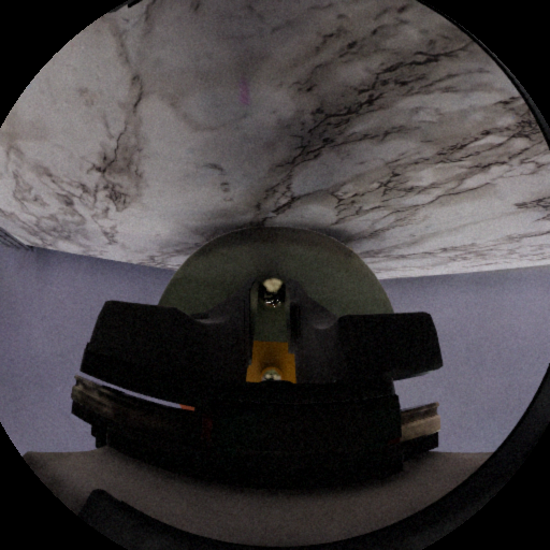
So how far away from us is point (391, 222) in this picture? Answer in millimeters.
153 millimeters
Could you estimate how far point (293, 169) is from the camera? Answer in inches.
3.9 inches
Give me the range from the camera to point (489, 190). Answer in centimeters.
7.7 centimeters
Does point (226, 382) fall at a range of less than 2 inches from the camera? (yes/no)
yes
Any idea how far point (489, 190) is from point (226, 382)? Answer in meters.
0.162 meters
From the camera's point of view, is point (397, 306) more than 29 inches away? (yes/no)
no
